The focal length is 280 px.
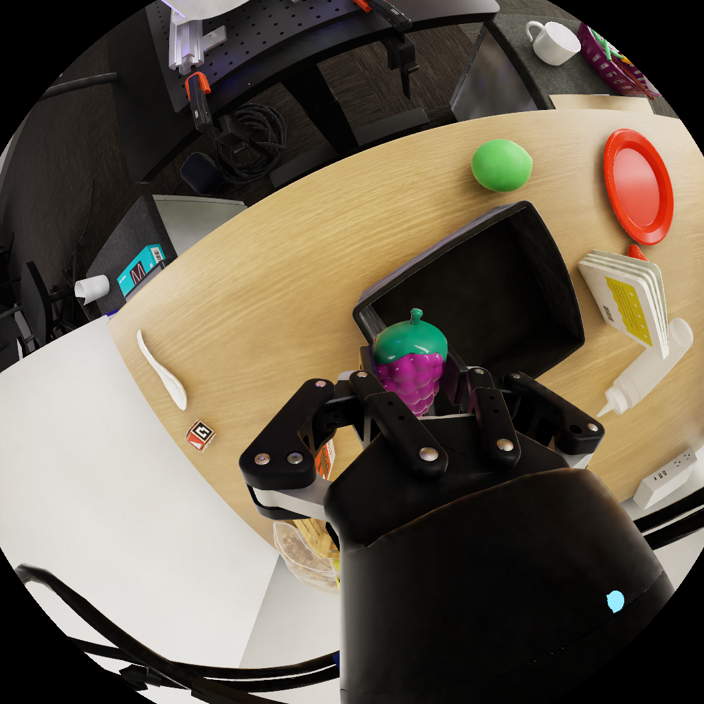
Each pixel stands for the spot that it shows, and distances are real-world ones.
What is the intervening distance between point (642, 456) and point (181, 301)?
0.82m

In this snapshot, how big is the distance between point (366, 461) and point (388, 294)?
0.663ft

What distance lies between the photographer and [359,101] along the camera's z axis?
72.9cm

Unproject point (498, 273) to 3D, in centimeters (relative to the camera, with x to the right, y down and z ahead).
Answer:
(14.0, -7.4, 23.2)

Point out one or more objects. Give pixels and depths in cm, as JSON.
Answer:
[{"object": "white book", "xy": [635, 308], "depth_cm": 14.8}, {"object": "white spoon", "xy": [173, 386], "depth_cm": 35.5}, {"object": "white cup", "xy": [101, 287], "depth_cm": 52.0}, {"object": "squeeze bottle", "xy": [630, 382], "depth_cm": 21.6}, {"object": "red plate", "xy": [634, 214], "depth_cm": 16.6}]

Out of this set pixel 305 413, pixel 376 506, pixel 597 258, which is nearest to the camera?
pixel 376 506

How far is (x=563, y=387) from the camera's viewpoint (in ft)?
0.89

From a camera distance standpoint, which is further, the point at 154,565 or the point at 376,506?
the point at 154,565

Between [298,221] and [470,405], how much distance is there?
22.6 cm

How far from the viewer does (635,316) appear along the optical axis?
155mm

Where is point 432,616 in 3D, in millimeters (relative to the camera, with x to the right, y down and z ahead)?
(11, 37, 25)

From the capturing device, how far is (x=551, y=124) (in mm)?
157

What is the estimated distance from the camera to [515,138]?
175mm

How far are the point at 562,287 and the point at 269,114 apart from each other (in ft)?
3.63

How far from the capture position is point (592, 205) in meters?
0.18

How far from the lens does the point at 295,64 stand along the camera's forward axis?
0.668 feet

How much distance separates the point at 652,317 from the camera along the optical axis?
0.13 m

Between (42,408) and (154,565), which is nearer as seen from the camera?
(42,408)
